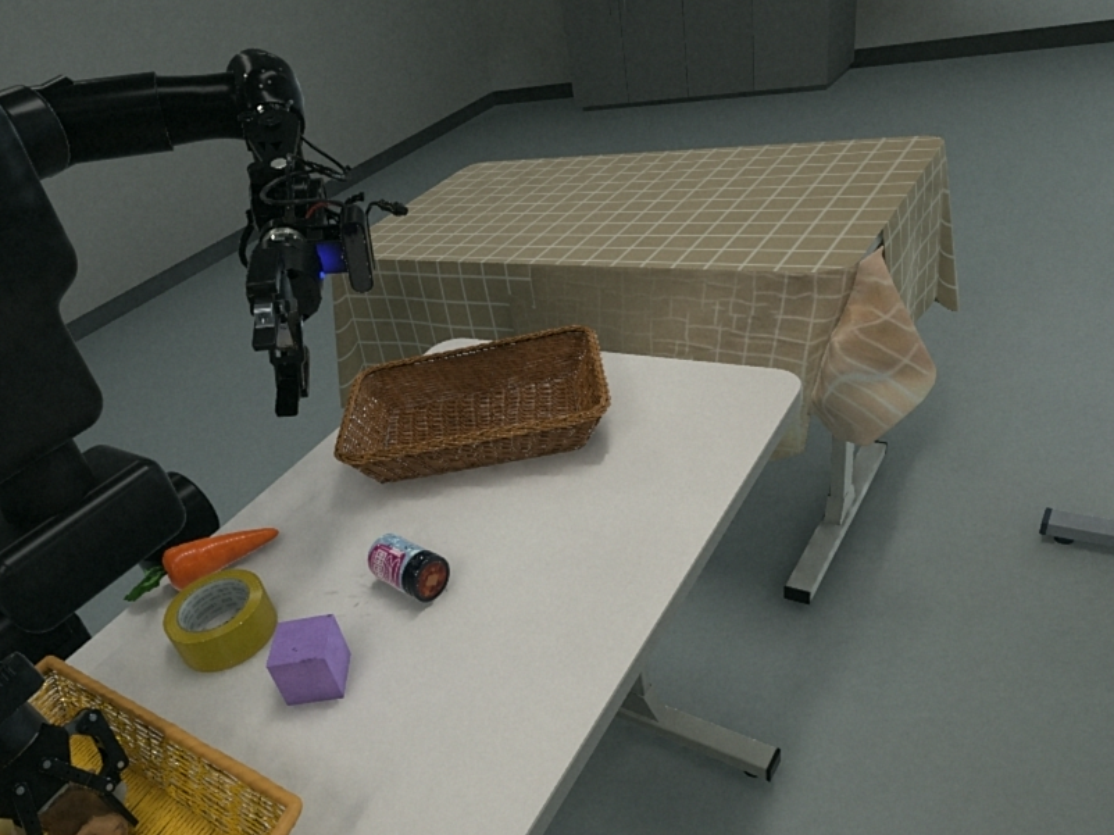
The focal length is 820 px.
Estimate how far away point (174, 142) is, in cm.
101.2
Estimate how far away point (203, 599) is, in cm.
90.8
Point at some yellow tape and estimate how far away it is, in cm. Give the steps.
Location: (228, 639)
Edge pixels: (173, 644), (269, 596)
Span in the image = √((269 - 173)² + (644 - 596)²) = 107 px
True span ≈ 10.7 cm
Depth = focal length · true span / span in the image = 820 · 10.7 / 107 = 82.0 cm
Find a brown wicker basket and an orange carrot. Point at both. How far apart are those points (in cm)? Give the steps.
Brown wicker basket: at (453, 443), depth ≈ 97.8 cm
Orange carrot: at (184, 556), depth ≈ 95.7 cm
Difference in the image plane ≈ 34.3 cm
Depth difference = 97.8 - 95.7 = 2.1 cm
Total distance = √(difference in the image plane² + depth difference²) = √(34.3² + 2.1²) = 34.4 cm
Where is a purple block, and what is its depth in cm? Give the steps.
Location: (317, 666)
Edge pixels: (302, 618), (314, 701)
Span in the image = √((314 - 302)² + (701 - 618)²) = 84 px
True span ≈ 8.0 cm
Depth = focal length · true span / span in the image = 820 · 8.0 / 84 = 78.1 cm
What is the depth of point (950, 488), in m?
1.86
